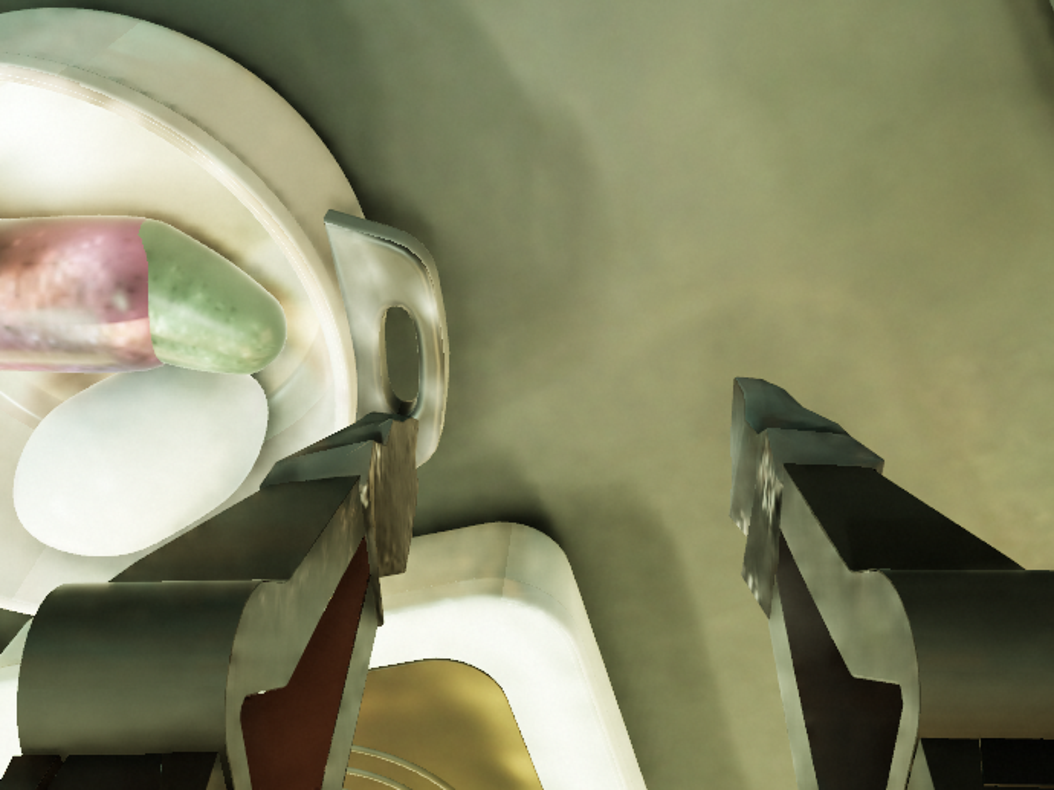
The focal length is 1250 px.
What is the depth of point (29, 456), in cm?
24.6
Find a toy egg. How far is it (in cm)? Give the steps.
Pixel: (206, 440)
Endpoints: (18, 517), (264, 394)
Size in pixels = √((264 − 18)² + (517 − 394)²) = 275 px
Real size ≈ 5.3 cm
Depth = focal length × real size / size in pixels = 1250 × 5.3 / 275 = 24.1 cm
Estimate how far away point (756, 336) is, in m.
0.272
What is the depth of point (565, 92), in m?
0.247
